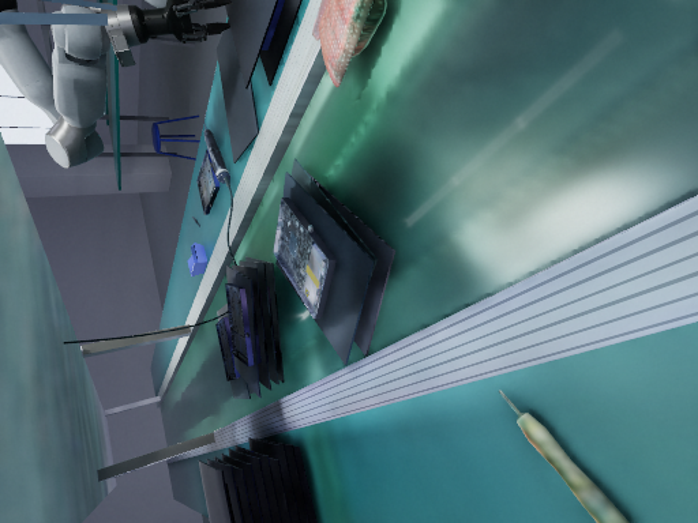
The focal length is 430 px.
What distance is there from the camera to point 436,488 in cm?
60.1

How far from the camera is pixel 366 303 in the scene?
73.6cm

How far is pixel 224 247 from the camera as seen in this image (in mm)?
1386

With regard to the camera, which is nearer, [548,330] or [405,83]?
[548,330]

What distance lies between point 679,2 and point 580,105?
0.094m

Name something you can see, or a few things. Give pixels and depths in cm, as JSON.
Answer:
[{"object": "dark grey rectangular sheet", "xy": [254, 27], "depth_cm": 82.3}, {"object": "rail", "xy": [296, 98], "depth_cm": 80.6}, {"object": "red plastic bag", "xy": [361, 18], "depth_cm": 57.8}, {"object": "circuit board", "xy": [312, 289], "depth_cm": 78.9}]

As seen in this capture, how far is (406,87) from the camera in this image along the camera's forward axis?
58.4cm

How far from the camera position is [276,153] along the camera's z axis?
3.100ft

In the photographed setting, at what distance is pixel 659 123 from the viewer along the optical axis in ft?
1.107

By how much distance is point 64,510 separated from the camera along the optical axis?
2.474 feet

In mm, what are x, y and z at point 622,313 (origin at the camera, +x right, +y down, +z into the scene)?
(224, 43, 351)

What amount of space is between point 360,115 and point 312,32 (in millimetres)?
173

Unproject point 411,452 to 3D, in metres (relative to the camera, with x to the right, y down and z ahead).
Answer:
(0.093, 0.288, 0.644)

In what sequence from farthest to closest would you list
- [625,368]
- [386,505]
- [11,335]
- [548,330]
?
[386,505], [11,335], [548,330], [625,368]

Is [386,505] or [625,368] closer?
[625,368]

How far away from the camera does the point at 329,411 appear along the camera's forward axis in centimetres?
86.2

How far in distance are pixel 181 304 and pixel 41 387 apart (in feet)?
5.367

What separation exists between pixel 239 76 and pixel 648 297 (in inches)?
39.34
